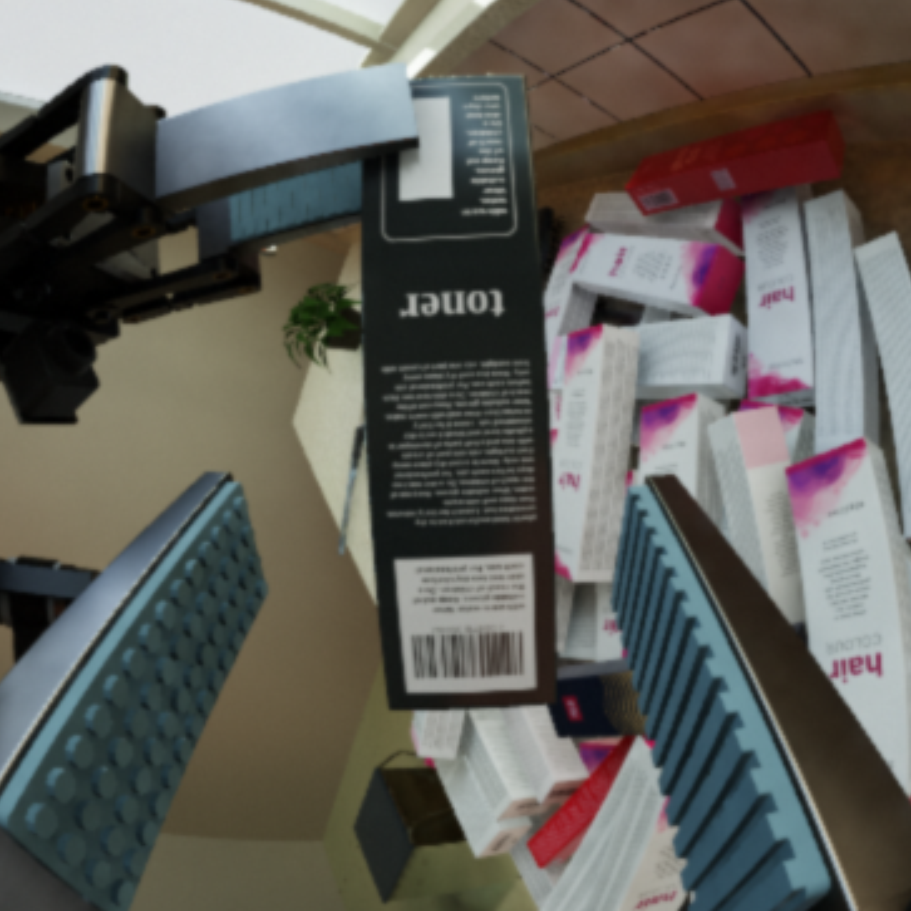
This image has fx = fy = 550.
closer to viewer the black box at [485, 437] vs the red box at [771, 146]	the black box
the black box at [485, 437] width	0.040 m
